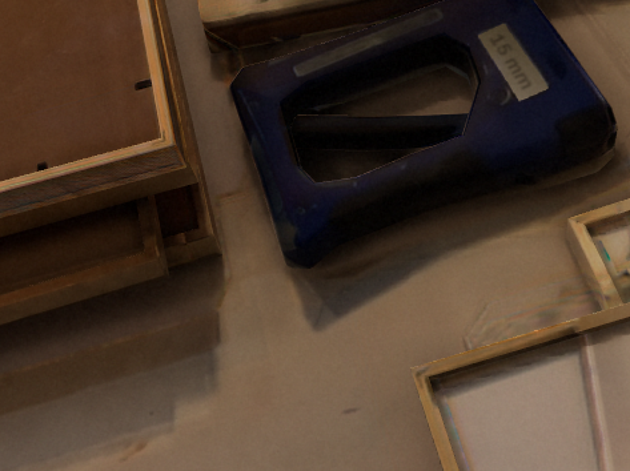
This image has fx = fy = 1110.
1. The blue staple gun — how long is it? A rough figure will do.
Approx. 18 cm.
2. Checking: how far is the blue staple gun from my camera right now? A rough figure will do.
Approx. 57 cm.
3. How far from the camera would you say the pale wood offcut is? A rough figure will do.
Approx. 64 cm.
